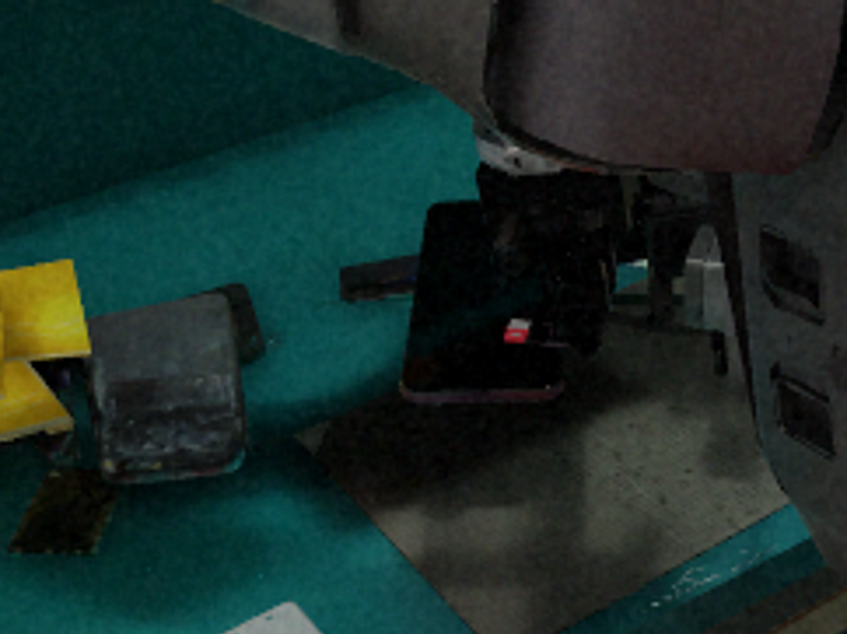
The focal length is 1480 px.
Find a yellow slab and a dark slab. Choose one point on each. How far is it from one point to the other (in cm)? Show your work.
Yellow slab: at (33, 299), depth ≈ 87.3 cm
Dark slab: at (257, 341), depth ≈ 88.7 cm
Difference in the image plane ≈ 13.1 cm
Depth difference = 88.7 - 87.3 = 1.4 cm
Straight-line distance = √(difference in the image plane² + depth difference²) = √(13.1² + 1.4²) = 13.2 cm
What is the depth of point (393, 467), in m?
0.815
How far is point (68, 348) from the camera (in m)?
0.839
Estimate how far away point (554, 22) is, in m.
0.393
